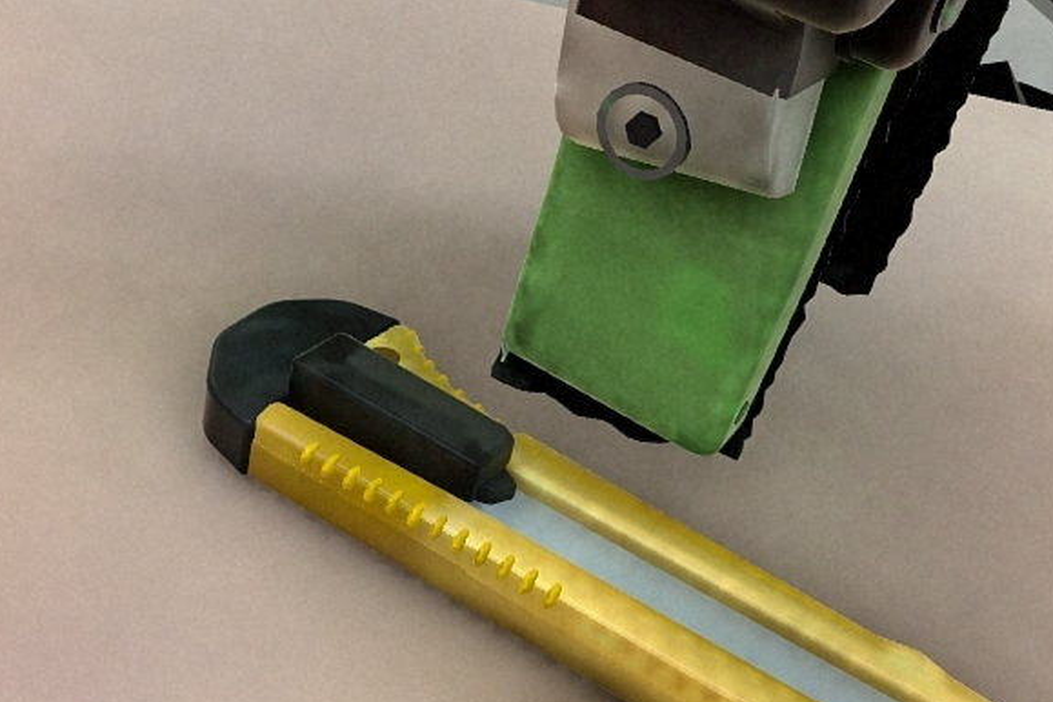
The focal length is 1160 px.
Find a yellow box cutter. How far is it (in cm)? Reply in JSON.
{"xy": [459, 528], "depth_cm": 15.3}
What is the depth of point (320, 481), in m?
0.160
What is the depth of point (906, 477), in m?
0.205
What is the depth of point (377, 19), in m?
0.333
